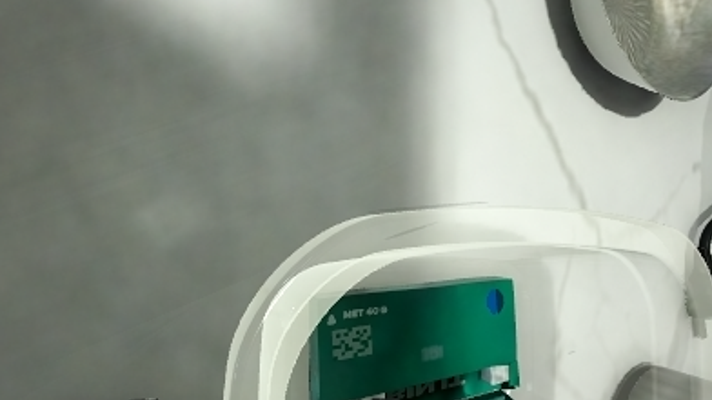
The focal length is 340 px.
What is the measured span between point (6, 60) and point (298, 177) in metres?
0.089

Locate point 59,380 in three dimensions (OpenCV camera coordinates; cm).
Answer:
(-8.4, 5.2, 9.1)

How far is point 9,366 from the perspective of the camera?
0.087 m

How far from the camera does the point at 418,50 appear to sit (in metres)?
0.156

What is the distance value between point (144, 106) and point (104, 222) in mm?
38

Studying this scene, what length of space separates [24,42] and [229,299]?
95 millimetres

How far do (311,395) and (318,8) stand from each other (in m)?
0.144

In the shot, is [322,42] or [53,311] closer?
[53,311]

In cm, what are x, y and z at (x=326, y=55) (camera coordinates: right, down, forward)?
(-1.2, -5.6, 13.6)

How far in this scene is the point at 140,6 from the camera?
0.357ft

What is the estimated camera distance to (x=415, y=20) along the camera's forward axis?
0.513 ft

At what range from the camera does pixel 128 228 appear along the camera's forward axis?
0.335 ft

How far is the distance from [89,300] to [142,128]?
0.178ft

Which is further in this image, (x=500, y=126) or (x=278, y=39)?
(x=500, y=126)

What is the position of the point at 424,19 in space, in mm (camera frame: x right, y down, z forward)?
(30, -80, 159)

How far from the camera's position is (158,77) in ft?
0.359

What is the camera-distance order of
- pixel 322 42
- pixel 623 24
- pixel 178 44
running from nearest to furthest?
1. pixel 178 44
2. pixel 322 42
3. pixel 623 24

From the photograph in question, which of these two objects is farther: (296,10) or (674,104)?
(674,104)

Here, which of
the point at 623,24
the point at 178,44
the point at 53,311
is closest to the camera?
the point at 53,311

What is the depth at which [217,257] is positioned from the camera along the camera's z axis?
0.370 feet

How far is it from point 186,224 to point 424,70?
0.117 m

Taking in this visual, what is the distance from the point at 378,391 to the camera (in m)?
0.119

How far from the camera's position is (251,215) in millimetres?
119
